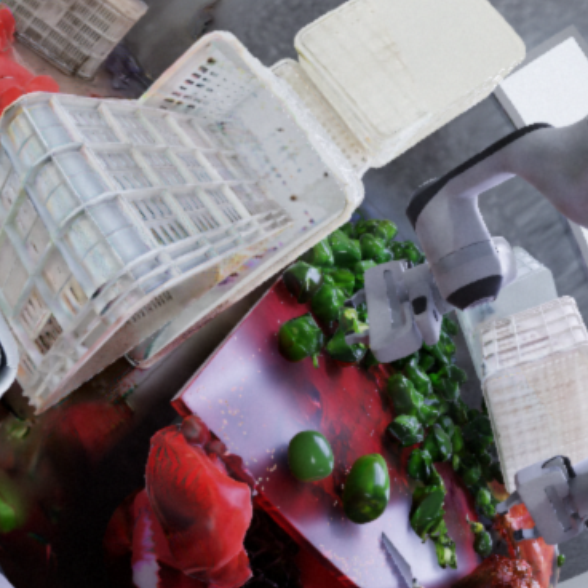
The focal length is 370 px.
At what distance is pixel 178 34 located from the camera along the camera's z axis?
1.38 meters

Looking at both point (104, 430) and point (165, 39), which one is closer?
point (104, 430)

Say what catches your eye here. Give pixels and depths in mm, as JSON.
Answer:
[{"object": "beige basket", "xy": [69, 8], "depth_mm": 805}, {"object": "small red bag", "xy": [195, 476], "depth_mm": 313}]

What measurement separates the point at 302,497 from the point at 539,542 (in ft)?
3.84

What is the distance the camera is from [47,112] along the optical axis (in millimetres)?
320

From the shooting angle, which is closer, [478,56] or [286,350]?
[286,350]

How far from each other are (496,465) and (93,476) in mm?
1195

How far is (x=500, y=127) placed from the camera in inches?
47.17

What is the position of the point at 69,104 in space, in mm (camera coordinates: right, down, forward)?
(-268, -231, 355)

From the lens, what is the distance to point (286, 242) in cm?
81.7

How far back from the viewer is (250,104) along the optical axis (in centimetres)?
73.6

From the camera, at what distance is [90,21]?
2.852 ft

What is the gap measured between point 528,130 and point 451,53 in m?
0.55

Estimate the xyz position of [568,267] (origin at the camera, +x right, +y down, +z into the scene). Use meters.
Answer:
(1.158, -0.107, 1.287)

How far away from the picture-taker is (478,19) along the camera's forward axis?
66.1cm

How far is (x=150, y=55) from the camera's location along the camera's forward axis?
56.73 inches

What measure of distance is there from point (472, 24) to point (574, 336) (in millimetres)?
805

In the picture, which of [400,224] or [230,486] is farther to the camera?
[400,224]
